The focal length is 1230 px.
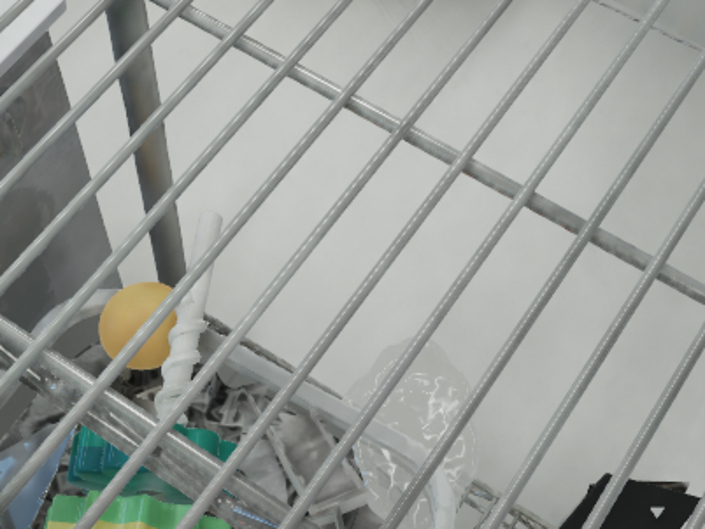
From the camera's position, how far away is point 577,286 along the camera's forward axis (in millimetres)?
1170

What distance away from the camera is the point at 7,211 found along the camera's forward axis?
806mm

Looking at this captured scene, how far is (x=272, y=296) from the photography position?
32.4cm

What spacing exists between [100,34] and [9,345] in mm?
1026

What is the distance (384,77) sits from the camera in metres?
1.29

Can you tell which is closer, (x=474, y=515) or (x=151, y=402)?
(x=151, y=402)

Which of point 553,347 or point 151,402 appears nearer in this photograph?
point 151,402

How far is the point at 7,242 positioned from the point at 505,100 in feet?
1.79

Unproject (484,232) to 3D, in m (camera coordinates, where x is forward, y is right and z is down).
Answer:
(1.197, 0.128, -0.031)

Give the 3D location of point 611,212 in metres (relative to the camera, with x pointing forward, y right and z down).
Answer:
(1.214, 0.253, -0.051)

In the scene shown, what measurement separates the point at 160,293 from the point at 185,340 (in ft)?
0.16

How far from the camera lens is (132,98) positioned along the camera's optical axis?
717mm

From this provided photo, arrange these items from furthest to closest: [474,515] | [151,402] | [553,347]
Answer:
[553,347], [474,515], [151,402]

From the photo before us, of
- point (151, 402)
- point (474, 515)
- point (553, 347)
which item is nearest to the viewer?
point (151, 402)

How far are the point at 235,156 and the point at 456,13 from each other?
11.86 inches

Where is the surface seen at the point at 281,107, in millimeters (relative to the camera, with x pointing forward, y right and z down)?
(1265, -73, -161)

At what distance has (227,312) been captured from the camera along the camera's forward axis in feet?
3.75

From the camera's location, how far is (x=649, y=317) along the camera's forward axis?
115.6 cm

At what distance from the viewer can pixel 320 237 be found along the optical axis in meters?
0.33

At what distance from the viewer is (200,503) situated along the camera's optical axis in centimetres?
29.3

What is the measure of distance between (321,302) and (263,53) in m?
0.79

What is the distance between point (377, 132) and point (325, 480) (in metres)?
0.97
